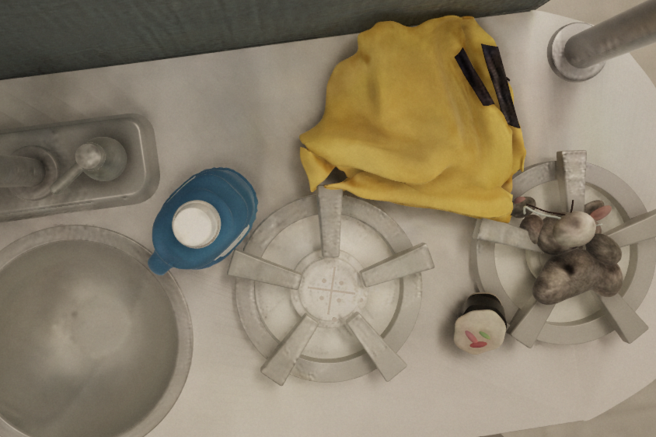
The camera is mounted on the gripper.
Q1. Tell me the width of the yellow cloth @ 458,143 in the real world. Roughly is fine. Tell me briefly.
A1. Best guess: 0.14 metres.

Q2. How far apart are the tap handle @ 110,157 and the sink bowl @ 37,357 in real space, point to point? Roughly is fine. Tell me briefly.
A2. The distance is about 0.19 metres.

